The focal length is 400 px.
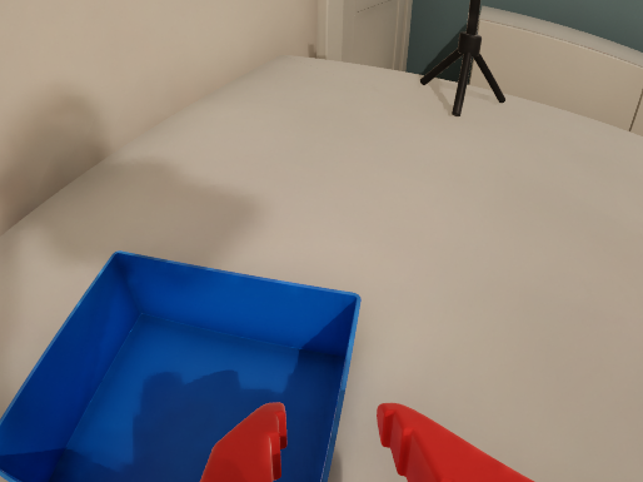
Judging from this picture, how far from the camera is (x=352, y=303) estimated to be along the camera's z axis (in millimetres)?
153

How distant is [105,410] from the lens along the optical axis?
0.479 ft

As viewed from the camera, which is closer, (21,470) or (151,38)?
(21,470)

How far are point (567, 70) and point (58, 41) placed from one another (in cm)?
111.1

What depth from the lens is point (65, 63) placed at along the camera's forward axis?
9.46 inches

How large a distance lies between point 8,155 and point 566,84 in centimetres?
116.9

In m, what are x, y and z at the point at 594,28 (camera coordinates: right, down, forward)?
(1.004, -0.742, 1.079)

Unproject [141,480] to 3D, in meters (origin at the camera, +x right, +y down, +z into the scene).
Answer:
(-0.067, 0.093, 0.126)

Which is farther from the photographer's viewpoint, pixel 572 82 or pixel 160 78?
pixel 572 82

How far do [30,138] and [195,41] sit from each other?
213 mm

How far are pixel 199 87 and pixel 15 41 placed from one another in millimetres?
230

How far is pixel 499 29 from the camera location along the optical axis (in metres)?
0.884

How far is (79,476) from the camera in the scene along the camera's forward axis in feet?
0.398

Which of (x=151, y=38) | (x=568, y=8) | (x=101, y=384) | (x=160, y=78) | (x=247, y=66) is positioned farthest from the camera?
(x=568, y=8)

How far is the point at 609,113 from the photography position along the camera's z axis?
0.879 metres

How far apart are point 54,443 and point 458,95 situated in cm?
43.5

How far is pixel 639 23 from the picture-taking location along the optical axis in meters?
0.981

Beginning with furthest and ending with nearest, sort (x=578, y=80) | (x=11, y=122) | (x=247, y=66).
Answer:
(x=578, y=80), (x=247, y=66), (x=11, y=122)

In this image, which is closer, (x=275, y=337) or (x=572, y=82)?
(x=275, y=337)

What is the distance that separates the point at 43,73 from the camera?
0.737ft

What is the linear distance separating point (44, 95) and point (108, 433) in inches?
9.44

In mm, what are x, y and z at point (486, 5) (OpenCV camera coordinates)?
(614, -842, 1209)

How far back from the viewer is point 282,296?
158mm
